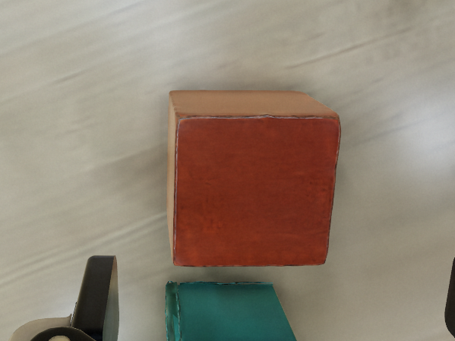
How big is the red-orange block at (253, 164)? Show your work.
Physical span ~ 6.3 cm
Edge pixels: (252, 266), (254, 90)
Apparent span = sqrt((254 - 252)**2 + (266 - 90)**2) = 176 px
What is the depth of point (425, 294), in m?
0.255
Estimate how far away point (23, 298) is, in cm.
24.8
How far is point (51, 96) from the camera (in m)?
0.223
